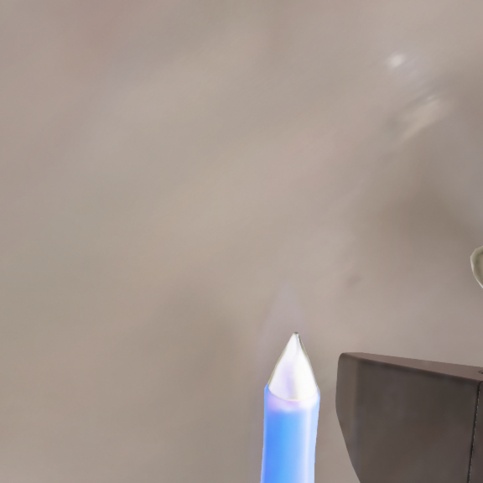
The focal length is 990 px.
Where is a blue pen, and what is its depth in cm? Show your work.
Location: (297, 439)
Edges: (264, 406), (318, 409)
Size in pixels = √((318 - 264)² + (409 - 406)²) = 54 px
Real size ≈ 1.3 cm
Distance = focal length · real size / size in pixels = 990 · 1.3 / 54 = 23.8 cm
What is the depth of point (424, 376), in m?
0.12
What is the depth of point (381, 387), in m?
0.14
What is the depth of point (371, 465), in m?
0.14
